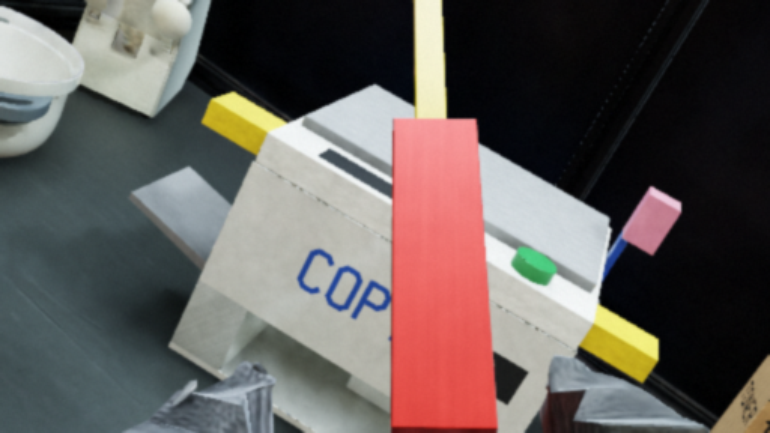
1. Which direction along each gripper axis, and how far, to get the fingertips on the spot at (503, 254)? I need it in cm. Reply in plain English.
The hand-frame displacement from the fingertips to the spot at (503, 254) is 5.0 cm to the right, 13.3 cm down and 24.9 cm forward.
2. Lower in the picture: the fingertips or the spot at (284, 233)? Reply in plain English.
The fingertips are lower in the picture.
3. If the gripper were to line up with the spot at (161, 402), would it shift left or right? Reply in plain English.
In the photo, the spot at (161, 402) is found to the left of the gripper.
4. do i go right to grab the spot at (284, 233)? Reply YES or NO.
NO
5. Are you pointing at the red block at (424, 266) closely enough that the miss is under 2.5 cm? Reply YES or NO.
YES
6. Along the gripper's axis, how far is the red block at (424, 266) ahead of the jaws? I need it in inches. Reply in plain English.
In the gripper's forward direction, the gap from the tips to the red block at (424, 266) measures 0.5 in.
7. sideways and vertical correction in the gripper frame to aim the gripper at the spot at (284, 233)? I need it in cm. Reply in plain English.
In the end effector's frame, pointing the fingers straight at the spot at (284, 233) calls for a shift of 5.0 cm to the left and 13.0 cm down.
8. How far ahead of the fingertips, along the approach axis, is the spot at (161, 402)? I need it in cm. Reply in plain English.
The forward offset of the spot at (161, 402) from the gripper's fingertips along the tool axis is 22.2 cm.
